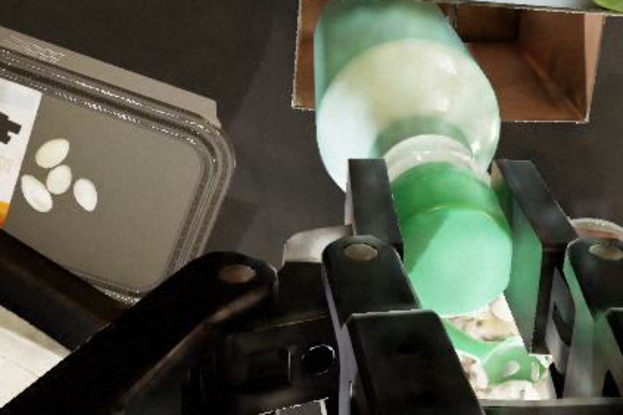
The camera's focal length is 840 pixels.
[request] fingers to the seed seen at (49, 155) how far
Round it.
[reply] approx. 31 cm
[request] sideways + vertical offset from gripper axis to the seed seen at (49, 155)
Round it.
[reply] left: 16 cm and down: 9 cm
